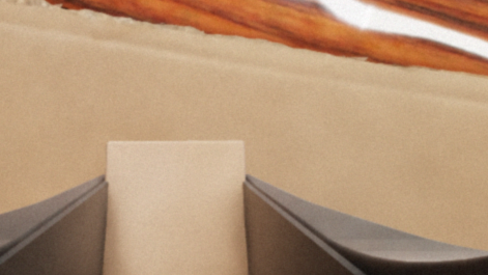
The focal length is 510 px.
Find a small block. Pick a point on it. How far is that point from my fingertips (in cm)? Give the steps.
Where the fingertips would meet: at (172, 189), depth ~ 11.8 cm
Small block: at (198, 220), depth ~ 10.3 cm
Forward = object depth - fingertip depth = 10.3 - 11.8 = -1.5 cm
Right of the fingertips ~ 0.5 cm
Down from the fingertips ~ 0.5 cm
Distance = sqrt(forward**2 + right**2 + down**2) = sqrt((-1.5)**2 + 0.5**2 + 0.5**2) = 1.7 cm
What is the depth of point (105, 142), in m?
0.223
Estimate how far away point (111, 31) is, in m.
0.239
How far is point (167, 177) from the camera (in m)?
0.105
